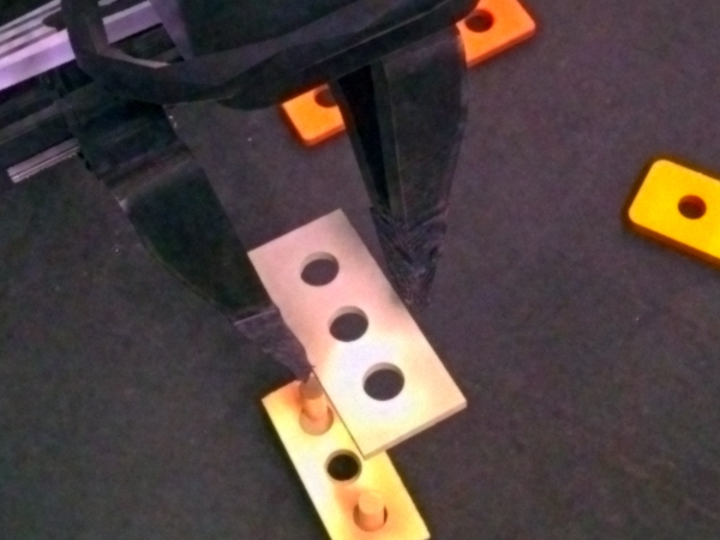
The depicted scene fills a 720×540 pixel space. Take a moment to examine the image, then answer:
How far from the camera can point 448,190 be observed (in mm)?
276

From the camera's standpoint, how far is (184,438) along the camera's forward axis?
15.70 inches

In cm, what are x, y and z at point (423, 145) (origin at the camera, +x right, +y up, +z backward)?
(1.5, 2.9, -26.3)

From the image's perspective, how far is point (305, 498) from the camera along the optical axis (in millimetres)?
388

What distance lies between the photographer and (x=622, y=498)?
385mm

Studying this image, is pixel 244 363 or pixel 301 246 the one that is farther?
pixel 244 363

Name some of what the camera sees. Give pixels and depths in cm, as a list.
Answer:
- short pale board (294,301): 30.6 cm

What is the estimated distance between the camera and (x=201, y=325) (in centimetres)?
41.7

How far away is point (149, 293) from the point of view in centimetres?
42.4

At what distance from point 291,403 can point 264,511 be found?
0.04 metres

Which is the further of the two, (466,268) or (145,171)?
(466,268)

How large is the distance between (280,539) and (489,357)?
0.10m

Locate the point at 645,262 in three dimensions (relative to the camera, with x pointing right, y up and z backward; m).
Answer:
(0.107, 0.003, -0.423)

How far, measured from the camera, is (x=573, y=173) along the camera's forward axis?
0.44 meters

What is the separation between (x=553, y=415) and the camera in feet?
1.31

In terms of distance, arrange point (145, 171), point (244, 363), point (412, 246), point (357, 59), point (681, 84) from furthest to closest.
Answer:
point (681, 84)
point (244, 363)
point (412, 246)
point (145, 171)
point (357, 59)

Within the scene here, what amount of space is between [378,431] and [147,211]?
87 mm

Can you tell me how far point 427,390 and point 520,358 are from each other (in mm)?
127
